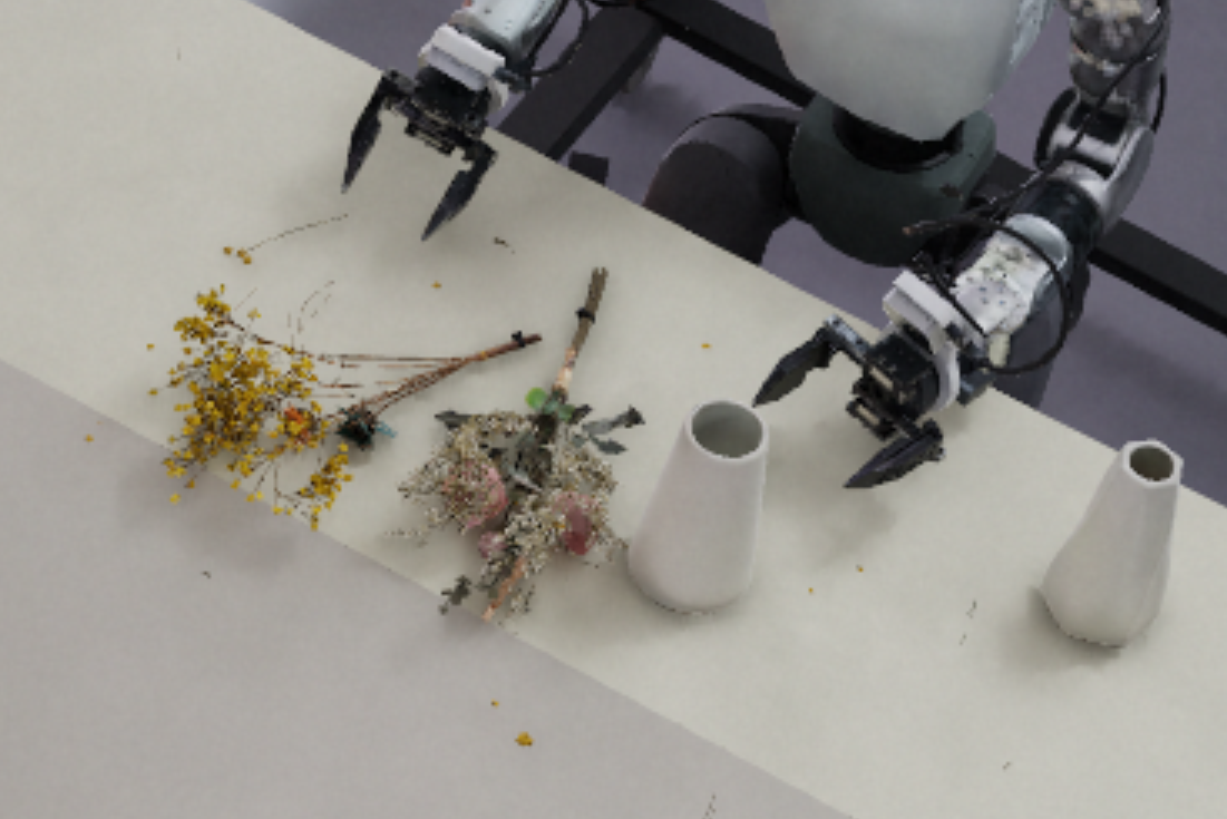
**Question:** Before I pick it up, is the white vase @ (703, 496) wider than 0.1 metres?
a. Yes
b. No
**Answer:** b

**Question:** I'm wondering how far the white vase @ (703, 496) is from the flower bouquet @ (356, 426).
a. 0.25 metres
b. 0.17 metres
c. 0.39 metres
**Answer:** a

